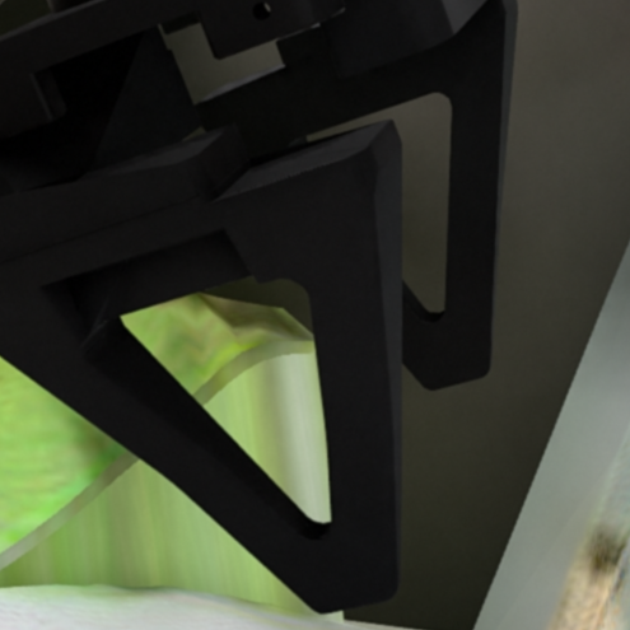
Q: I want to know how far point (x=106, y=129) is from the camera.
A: roughly 25.2 cm
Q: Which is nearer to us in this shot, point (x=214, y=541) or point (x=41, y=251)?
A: point (x=41, y=251)
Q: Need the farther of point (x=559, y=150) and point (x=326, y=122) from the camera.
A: point (x=559, y=150)
